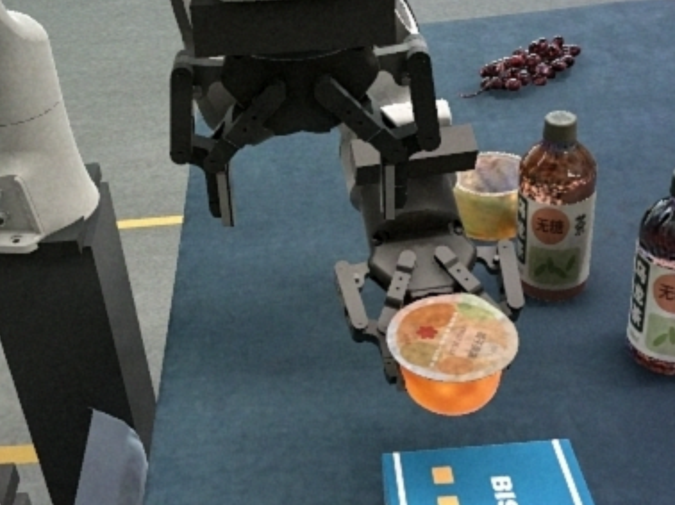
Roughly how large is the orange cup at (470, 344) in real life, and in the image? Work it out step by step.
Actual span ≈ 8.5 cm
Opposite edges: (402, 374), (514, 326)
Apparent span = √((514 − 402)² + (374 − 326)²) = 122 px
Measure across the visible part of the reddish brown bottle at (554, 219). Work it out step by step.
Actual span ≈ 6.5 cm
Opposite edges: (516, 217), (592, 221)
Apparent span = √((592 − 516)² + (221 − 217)²) = 76 px
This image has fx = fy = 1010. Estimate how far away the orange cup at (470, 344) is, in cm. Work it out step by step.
Distance from the camera = focal length × actual span ÷ apparent span = 1010 × 8.5 ÷ 122 = 70.4 cm
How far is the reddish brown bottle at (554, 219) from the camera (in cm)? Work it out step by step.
Distance from the camera = focal length × actual span ÷ apparent span = 1010 × 6.5 ÷ 76 = 86.4 cm
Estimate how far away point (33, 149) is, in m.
1.108
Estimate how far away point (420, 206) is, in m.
0.769
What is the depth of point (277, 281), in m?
1.042
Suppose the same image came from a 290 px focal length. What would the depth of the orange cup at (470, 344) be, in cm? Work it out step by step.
Distance from the camera = focal length × actual span ÷ apparent span = 290 × 8.5 ÷ 122 = 20.2 cm
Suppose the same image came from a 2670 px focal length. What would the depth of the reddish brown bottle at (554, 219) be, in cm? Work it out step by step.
Distance from the camera = focal length × actual span ÷ apparent span = 2670 × 6.5 ÷ 76 = 228.4 cm
